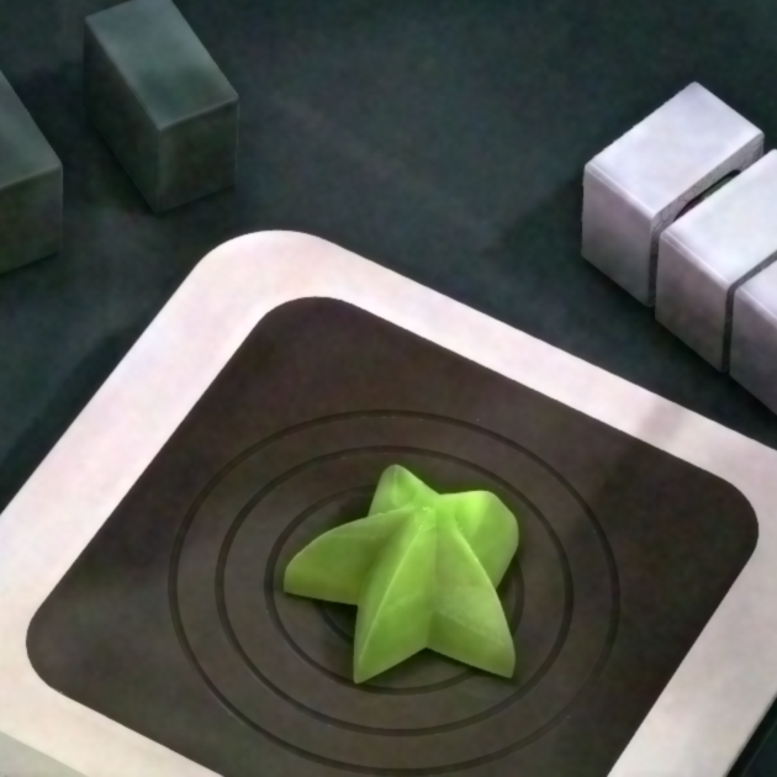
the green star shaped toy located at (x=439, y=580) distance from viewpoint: 100.3 centimeters
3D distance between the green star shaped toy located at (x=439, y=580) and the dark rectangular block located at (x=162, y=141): 14.6 centimeters
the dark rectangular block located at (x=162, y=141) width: 4.7 centimeters
